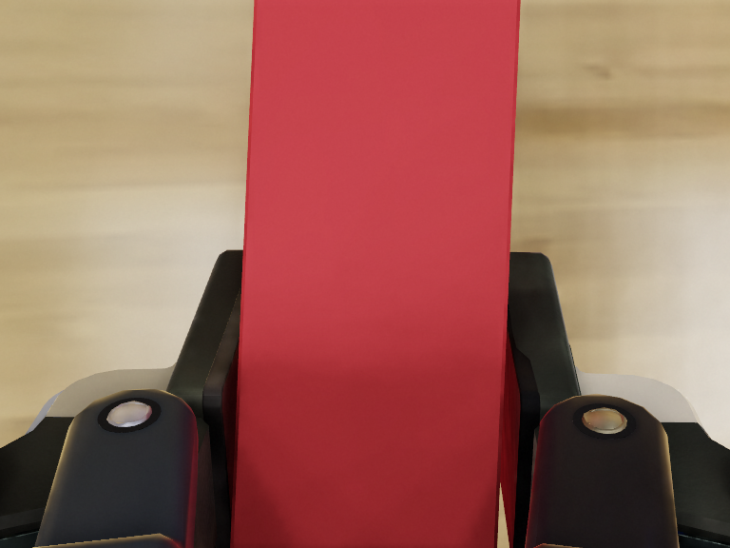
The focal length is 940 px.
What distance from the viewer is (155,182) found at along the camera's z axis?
0.194 m

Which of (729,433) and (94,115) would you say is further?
(729,433)

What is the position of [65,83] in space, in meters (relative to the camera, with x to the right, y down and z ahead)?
(-0.059, -0.038, 0.189)

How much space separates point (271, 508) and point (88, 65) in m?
0.120

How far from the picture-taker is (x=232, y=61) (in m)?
0.193

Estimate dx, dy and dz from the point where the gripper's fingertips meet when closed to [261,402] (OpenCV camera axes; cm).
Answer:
(-1.3, 0.7, -3.5)

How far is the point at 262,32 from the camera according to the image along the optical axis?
0.099 m

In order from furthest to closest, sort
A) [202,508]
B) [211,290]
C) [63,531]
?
[211,290], [202,508], [63,531]

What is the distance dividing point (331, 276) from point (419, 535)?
0.029m

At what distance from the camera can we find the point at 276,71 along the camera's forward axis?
0.099 metres

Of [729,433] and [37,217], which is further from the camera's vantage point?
[729,433]

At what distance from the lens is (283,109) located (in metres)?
0.099

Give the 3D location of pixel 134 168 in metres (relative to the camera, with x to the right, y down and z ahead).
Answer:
(-0.047, -0.021, 0.193)

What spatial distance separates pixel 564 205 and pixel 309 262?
123 millimetres

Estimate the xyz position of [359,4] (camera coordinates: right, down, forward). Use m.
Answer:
(-0.001, -0.028, 0.099)

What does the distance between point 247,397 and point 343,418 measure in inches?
0.41

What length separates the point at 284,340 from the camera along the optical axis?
0.099m

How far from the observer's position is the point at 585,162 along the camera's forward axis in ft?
0.687

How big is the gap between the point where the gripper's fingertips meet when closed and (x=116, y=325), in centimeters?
8.3

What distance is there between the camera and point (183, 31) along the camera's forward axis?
0.626 feet

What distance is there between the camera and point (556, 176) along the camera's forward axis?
0.685ft

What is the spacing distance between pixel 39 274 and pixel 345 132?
4.52 inches

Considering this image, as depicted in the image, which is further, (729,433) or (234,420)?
(729,433)

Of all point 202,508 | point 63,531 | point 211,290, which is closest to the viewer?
point 63,531

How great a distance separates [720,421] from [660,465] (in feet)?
0.519

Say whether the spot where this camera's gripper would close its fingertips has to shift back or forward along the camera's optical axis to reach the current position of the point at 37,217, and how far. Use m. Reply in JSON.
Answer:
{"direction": "forward", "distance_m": 0.057}

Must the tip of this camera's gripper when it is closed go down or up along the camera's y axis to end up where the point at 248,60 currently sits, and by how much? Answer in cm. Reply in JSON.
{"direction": "up", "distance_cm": 5.0}
